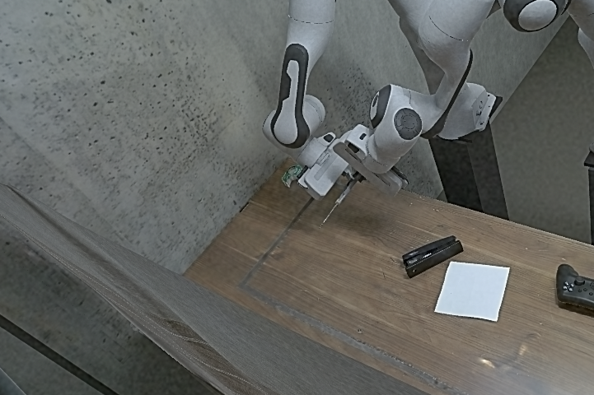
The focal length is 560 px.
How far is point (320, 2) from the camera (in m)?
1.272
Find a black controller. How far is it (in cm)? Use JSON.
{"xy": [566, 280], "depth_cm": 122.3}
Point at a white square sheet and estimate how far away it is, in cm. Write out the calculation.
Position in the image: (470, 297)
Edges: (442, 285), (503, 294)
Span in pixels = √((503 - 442)² + (294 - 285)²) = 62 px
Real span ≈ 14.7 cm
Depth = focal length · real span / span in pixels = 560 · 14.7 / 62 = 132.8 cm
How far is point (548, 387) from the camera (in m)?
1.132
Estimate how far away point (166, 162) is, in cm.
157.1
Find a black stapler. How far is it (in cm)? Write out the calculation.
Position in the image: (423, 260)
Edges: (405, 267), (459, 240)
Span in pixels = √((459 - 405)² + (267 - 240)²) = 60 px
Real span ≈ 15.2 cm
Depth = focal length · real span / span in pixels = 560 · 15.2 / 60 = 141.9 cm
